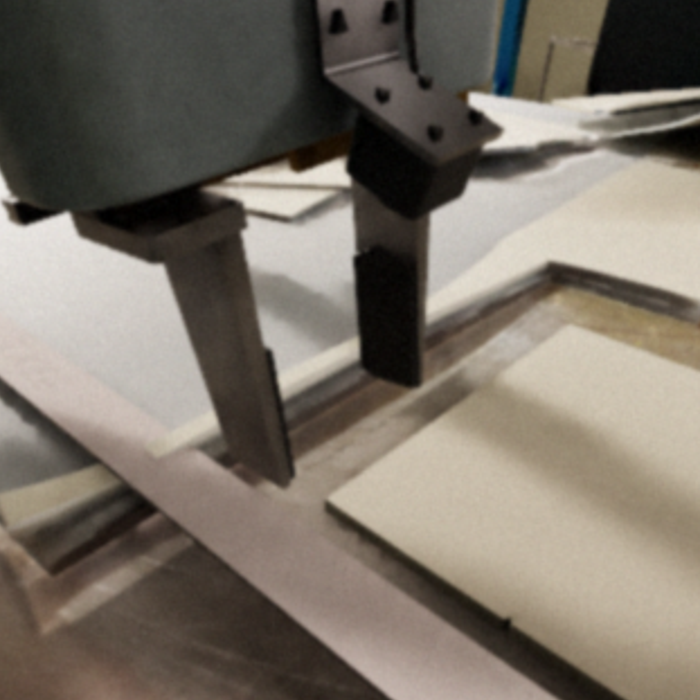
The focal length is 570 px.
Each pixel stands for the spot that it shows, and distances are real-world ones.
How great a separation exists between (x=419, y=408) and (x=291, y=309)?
150 millimetres

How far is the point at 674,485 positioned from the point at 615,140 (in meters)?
0.897

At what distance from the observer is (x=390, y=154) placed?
5.65 inches

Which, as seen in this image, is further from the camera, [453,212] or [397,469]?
[453,212]

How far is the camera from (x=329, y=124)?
0.503 feet

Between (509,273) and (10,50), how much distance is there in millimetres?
486

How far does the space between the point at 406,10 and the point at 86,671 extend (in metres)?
0.261

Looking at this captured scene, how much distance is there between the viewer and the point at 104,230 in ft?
0.461

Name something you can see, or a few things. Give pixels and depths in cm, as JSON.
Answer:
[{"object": "long flat strip", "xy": [271, 559], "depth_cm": 24.1}]

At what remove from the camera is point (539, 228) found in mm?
679

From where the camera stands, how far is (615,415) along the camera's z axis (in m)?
0.381

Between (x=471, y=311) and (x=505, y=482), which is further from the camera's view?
(x=471, y=311)

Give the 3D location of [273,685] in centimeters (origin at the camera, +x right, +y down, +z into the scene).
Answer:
(-3.3, 14.4, 22.1)

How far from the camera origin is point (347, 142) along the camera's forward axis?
16.7 centimetres

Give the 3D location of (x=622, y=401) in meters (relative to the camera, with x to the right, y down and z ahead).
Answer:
(0.186, 0.040, 0.395)

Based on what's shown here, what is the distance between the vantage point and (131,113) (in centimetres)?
11.5

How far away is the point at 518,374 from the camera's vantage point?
0.420 metres

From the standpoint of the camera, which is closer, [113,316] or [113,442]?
[113,442]
